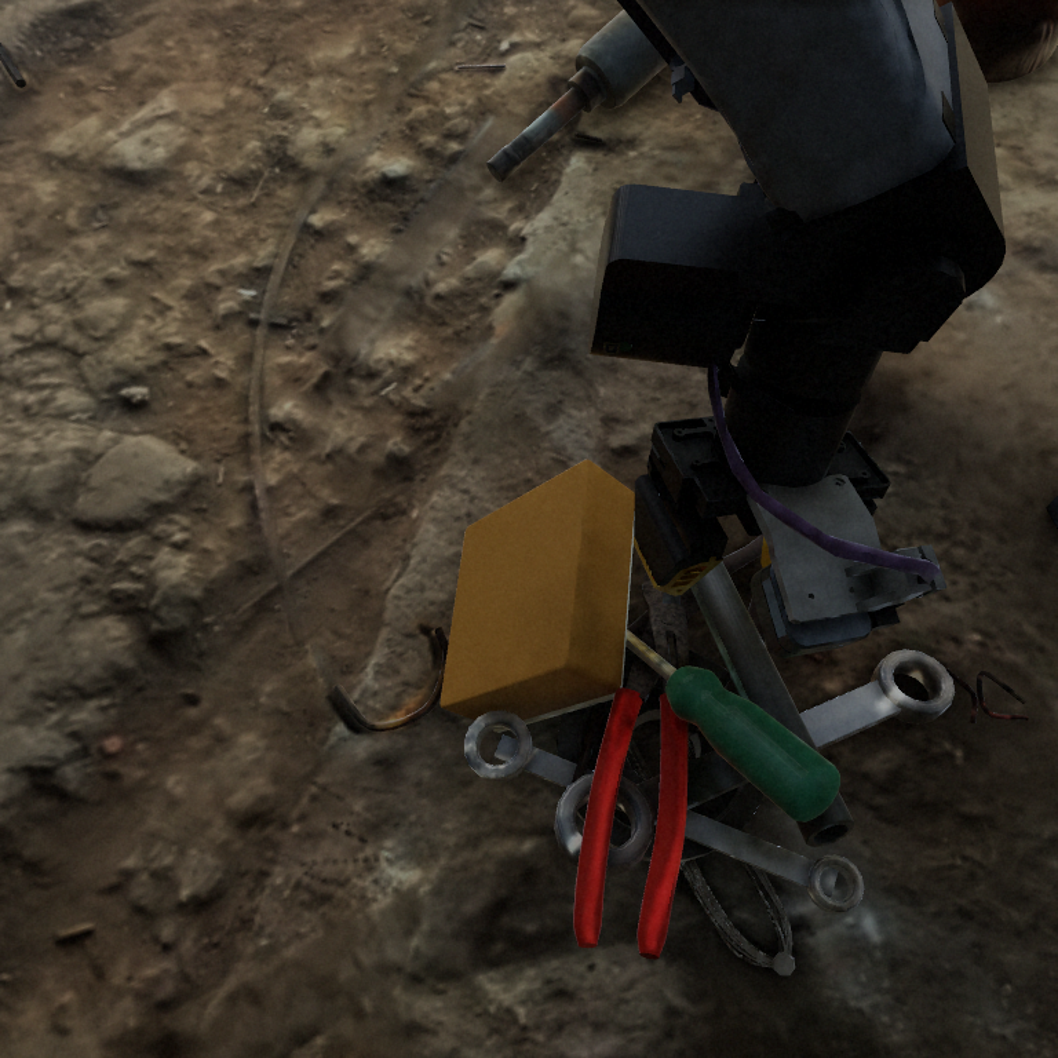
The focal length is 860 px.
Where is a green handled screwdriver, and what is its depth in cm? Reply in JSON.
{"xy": [758, 732], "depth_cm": 41.4}
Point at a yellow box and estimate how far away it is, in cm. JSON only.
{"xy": [507, 613], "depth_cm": 50.7}
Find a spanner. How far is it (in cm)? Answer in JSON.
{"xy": [824, 876], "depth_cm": 45.0}
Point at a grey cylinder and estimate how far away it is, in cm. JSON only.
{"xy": [620, 43], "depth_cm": 68.9}
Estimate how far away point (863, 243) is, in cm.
27.8
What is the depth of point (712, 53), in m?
0.231
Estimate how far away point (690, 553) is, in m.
0.417
